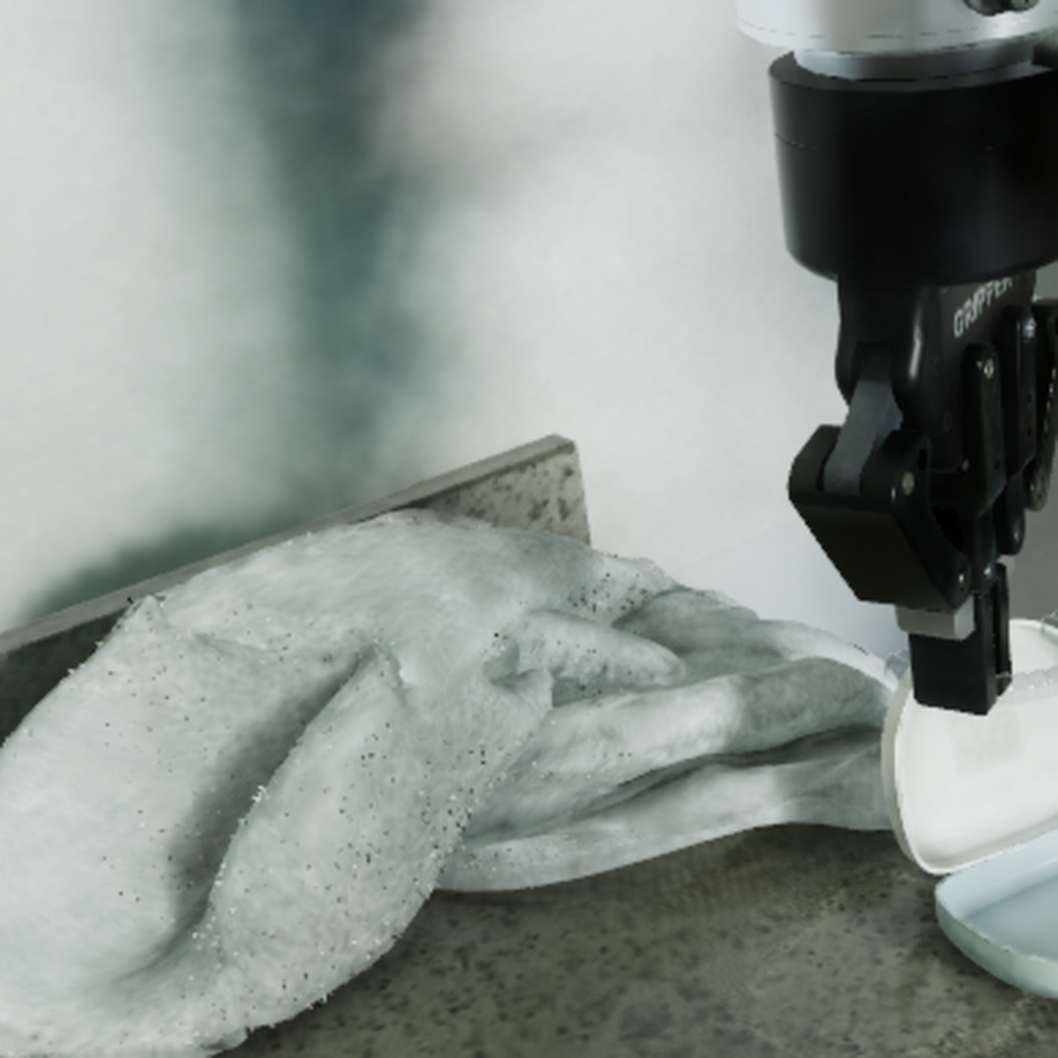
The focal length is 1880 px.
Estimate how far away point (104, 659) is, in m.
0.551
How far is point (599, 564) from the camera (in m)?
0.628
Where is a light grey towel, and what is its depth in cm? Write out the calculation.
Pixel: (458, 659)
Opposite edges: (282, 544), (409, 921)
Size in pixels = √((409 - 282)² + (921 - 544)²) = 398 px
True size ≈ 11.8 cm
Depth = focal length · true size / size in pixels = 1880 · 11.8 / 398 = 55.7 cm
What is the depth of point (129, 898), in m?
0.543
